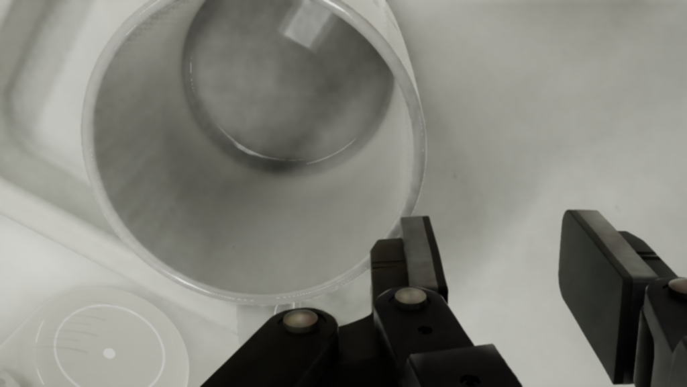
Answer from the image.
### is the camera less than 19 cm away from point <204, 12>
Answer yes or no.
no

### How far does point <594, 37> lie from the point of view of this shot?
about 25.4 cm

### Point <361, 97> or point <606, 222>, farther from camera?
point <361, 97>

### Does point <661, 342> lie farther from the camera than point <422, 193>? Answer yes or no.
no

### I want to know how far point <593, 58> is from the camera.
about 25.6 cm

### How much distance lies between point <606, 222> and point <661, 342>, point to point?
about 4.6 cm

